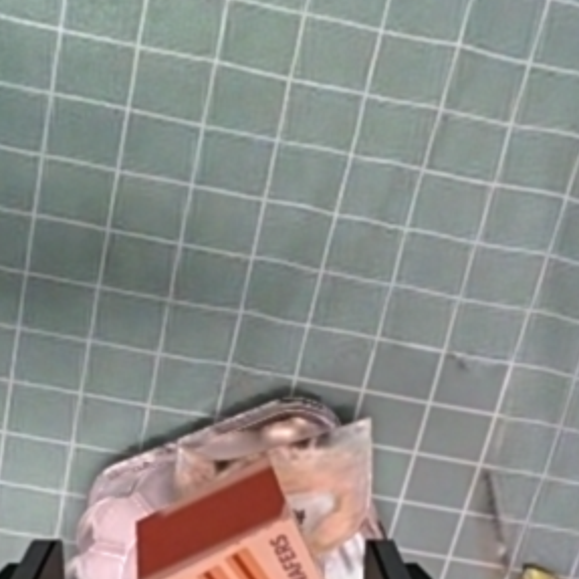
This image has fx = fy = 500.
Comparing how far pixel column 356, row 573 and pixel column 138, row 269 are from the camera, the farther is pixel column 356, row 573.
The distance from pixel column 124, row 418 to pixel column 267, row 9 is 0.28m.
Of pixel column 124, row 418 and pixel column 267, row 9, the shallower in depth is pixel column 267, row 9.
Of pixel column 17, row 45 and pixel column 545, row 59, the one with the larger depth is pixel column 545, row 59.
